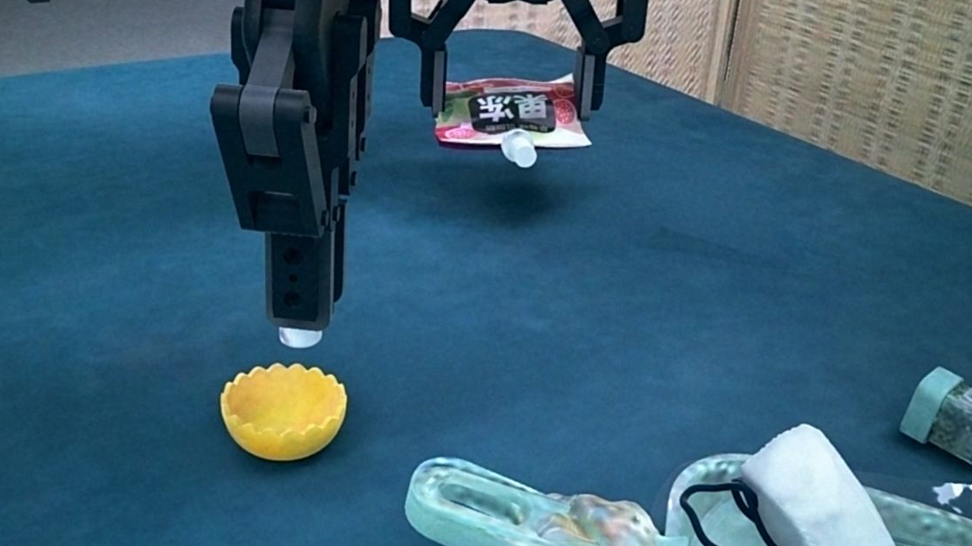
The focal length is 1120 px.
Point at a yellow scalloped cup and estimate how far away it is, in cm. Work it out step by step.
Pixel: (288, 421)
Edge pixels: (221, 411), (344, 411)
Apparent span = 344 - 221 = 123 px
Actual span ≈ 4.5 cm
Depth = focal length × actual span / apparent span = 1120 × 4.5 / 123 = 41.0 cm
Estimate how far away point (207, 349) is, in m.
0.487
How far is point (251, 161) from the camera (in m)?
0.311
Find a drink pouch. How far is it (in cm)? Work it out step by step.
Pixel: (538, 113)
Edge pixels: (436, 128), (576, 117)
Apparent span = √((576 - 436)² + (128 - 117)²) = 140 px
Actual span ≈ 7.8 cm
Depth = focal length × actual span / apparent span = 1120 × 7.8 / 140 = 62.4 cm
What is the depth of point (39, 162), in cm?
67.6
